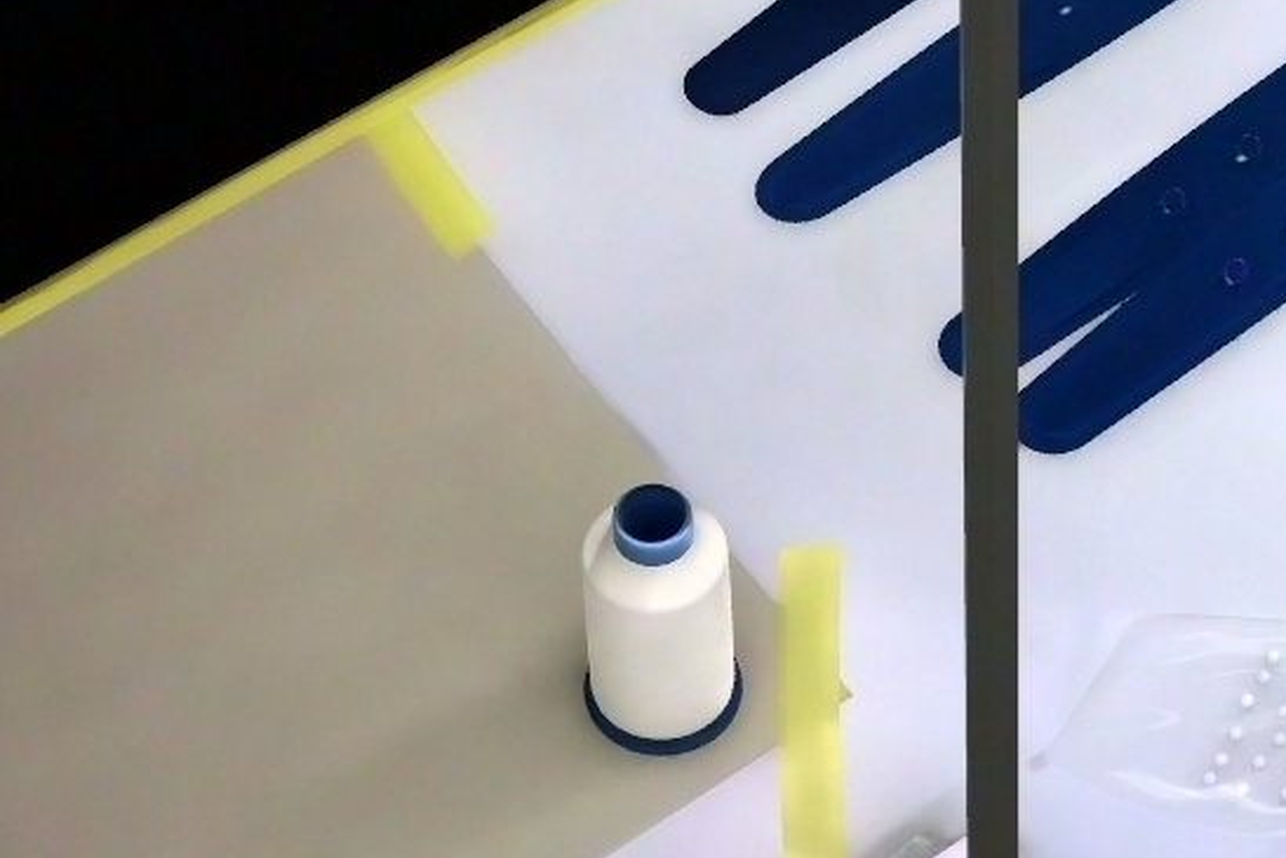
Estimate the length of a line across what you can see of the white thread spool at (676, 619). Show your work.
Actual size ≈ 5.2 cm
Edges: (585, 621), (730, 619)
Size in pixels = sqrt((730 - 585)^2 + (621 - 619)^2) = 145 px
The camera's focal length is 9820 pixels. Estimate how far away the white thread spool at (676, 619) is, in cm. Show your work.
Depth = focal length * actual size / size in pixels = 9820 * 5.2 / 145 = 352.2 cm
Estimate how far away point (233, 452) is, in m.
3.647
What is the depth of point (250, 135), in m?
4.677
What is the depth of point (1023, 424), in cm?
366.7
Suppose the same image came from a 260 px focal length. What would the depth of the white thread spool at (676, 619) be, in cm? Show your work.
Depth = focal length * actual size / size in pixels = 260 * 5.2 / 145 = 9.3 cm
